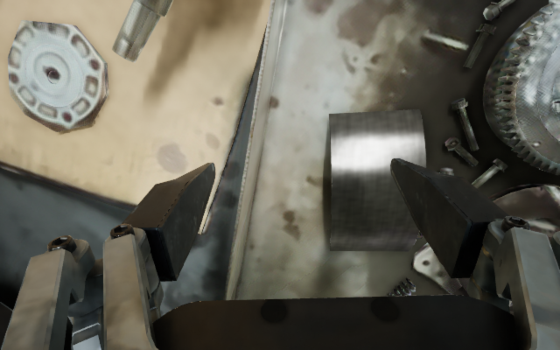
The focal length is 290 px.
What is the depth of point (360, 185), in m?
0.199
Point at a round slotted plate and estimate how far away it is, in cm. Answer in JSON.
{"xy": [38, 66], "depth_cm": 21.8}
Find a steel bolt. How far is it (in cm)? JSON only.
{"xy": [456, 146], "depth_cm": 20.0}
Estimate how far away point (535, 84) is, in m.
0.160
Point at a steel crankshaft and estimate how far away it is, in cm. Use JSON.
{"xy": [131, 31], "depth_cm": 16.4}
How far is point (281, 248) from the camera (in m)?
0.248
